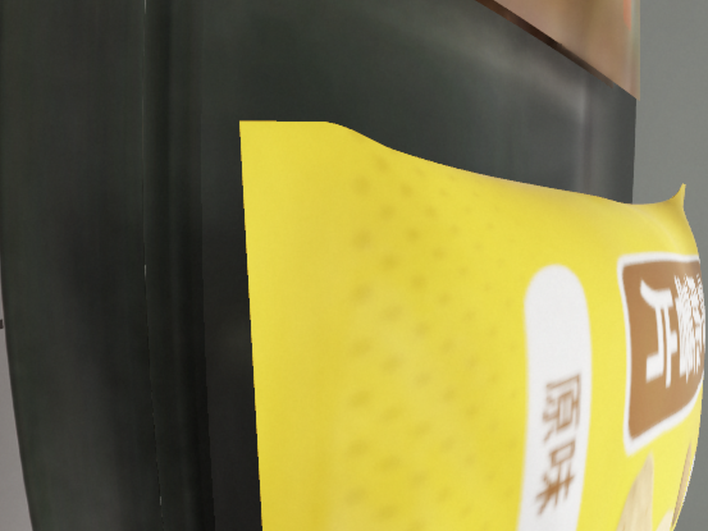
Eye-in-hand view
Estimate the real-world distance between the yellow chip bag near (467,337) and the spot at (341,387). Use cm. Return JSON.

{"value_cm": 1.9}

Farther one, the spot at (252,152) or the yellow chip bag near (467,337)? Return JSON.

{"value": "yellow chip bag near (467,337)"}

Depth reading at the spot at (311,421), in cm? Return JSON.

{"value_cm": 8.6}

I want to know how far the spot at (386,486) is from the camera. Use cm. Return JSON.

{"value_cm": 9.3}

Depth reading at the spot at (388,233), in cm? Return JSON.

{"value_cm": 8.7}

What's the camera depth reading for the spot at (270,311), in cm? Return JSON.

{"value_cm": 7.6}

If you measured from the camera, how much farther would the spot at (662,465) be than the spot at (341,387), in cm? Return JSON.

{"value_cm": 5.7}

